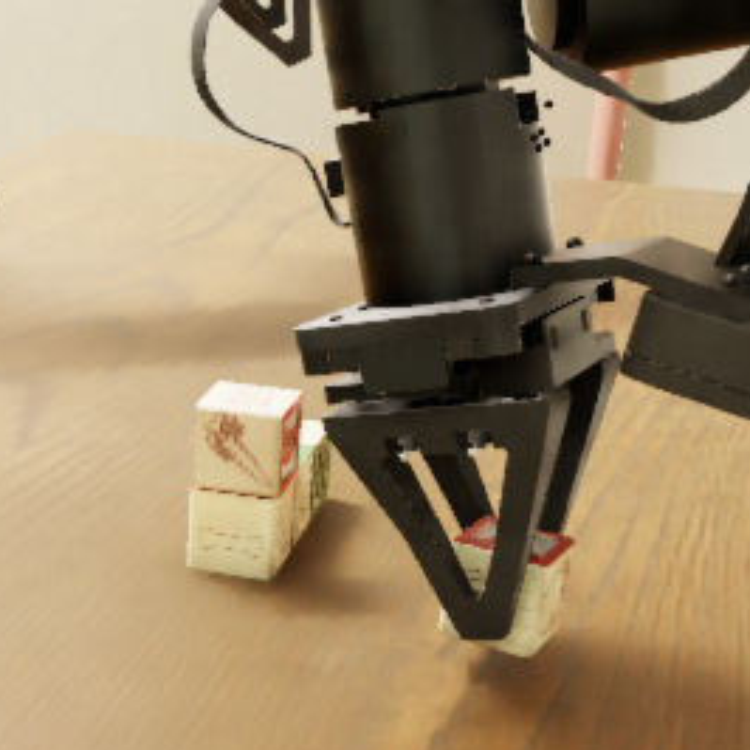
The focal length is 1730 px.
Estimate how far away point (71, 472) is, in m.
0.680
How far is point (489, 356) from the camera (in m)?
0.456
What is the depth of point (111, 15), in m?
1.661
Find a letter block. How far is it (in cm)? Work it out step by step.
Position in the image: (554, 559)
Edge pixels: (504, 651), (572, 539)
Span in pixels = √((572 - 504)² + (651 - 539)²) = 131 px
Actual span ≈ 4.1 cm
Depth = focal length · actual span / span in pixels = 1730 · 4.1 / 131 = 54.1 cm
